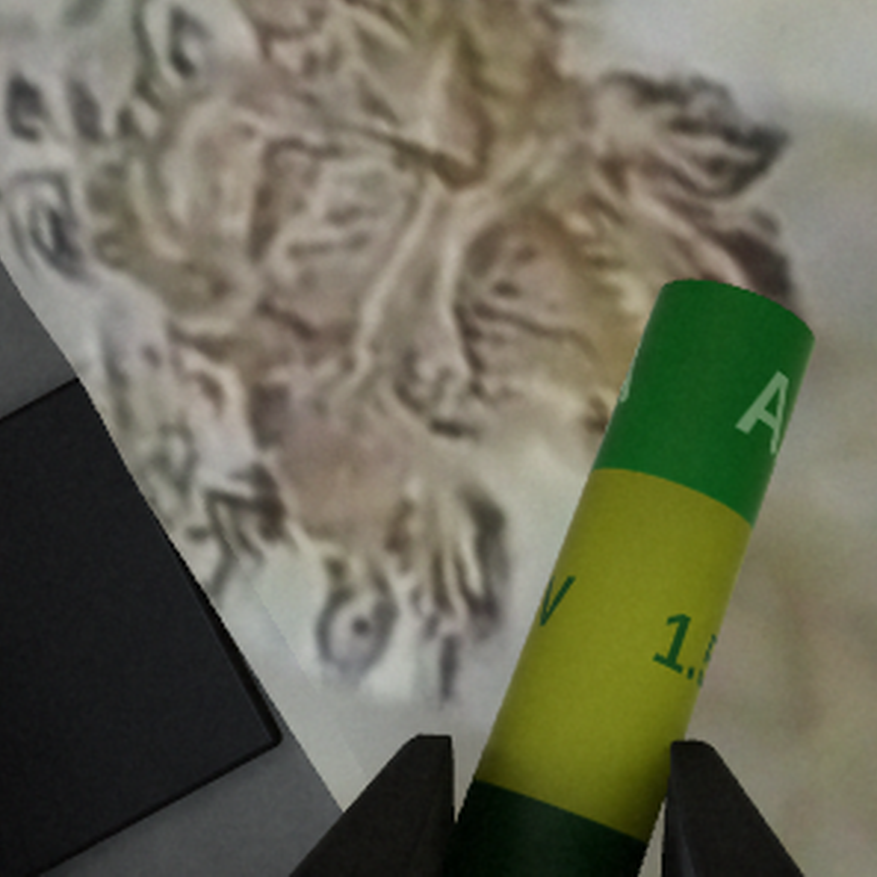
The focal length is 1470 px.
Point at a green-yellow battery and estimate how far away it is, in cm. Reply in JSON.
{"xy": [597, 736], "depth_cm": 10.5}
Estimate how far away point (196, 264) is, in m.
0.210
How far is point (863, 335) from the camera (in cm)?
20.8
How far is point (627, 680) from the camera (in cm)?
10.6
